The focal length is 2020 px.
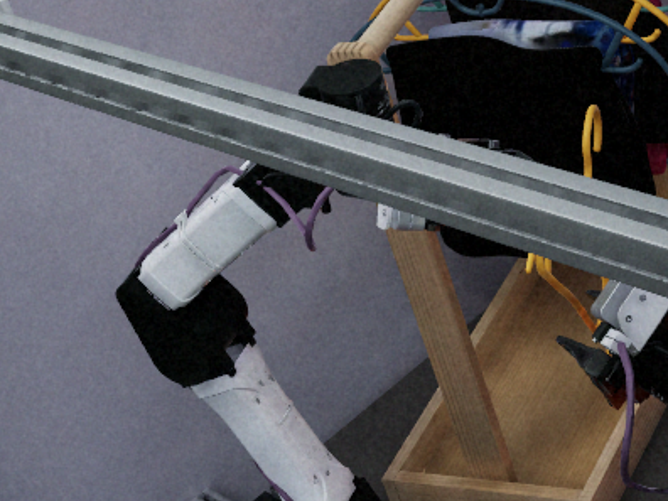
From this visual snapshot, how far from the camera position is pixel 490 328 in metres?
2.378

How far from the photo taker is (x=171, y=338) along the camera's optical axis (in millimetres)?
1907

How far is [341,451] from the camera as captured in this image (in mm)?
2345

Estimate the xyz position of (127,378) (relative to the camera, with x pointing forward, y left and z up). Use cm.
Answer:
(224.5, 23.0, -14.2)

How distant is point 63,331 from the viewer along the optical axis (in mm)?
2172

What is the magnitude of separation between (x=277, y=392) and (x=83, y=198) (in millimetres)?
333

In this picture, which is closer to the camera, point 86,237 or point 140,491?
point 86,237

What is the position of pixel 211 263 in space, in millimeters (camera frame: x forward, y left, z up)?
(1854, 112, -12)

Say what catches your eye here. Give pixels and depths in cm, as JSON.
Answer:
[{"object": "empty yellow hanger", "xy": [547, 275], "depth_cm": 163.6}]

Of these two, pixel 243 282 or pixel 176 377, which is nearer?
pixel 176 377

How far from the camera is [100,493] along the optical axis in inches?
89.08

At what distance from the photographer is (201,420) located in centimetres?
232.9

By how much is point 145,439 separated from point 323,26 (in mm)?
511

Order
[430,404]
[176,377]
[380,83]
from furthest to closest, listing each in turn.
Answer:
[430,404]
[176,377]
[380,83]

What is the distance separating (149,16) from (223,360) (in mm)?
427

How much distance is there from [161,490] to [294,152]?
4.320 ft

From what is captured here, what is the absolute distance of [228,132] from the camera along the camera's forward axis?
3.592ft

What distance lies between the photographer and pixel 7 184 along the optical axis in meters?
2.079
